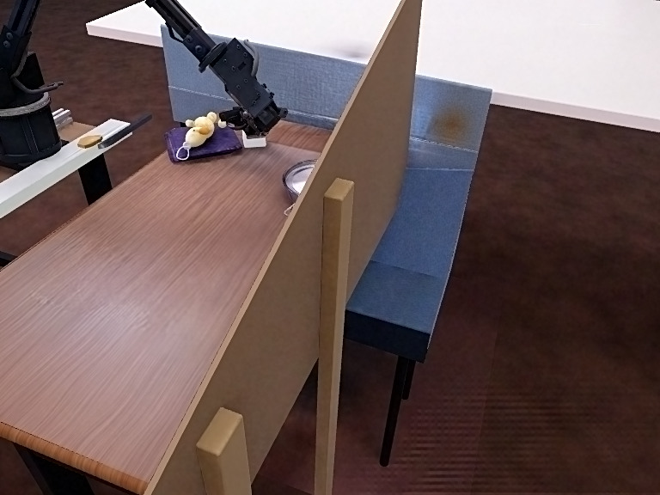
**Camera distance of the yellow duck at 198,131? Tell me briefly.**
82.9 centimeters or so.

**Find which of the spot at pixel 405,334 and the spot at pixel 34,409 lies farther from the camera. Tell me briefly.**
Probably the spot at pixel 405,334.

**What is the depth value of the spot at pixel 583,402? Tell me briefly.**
Somewhere near 132.0 centimeters.

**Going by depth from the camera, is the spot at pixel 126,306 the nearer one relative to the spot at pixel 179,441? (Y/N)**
N

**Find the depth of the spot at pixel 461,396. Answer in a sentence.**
The spot at pixel 461,396 sits about 132.2 centimeters away.

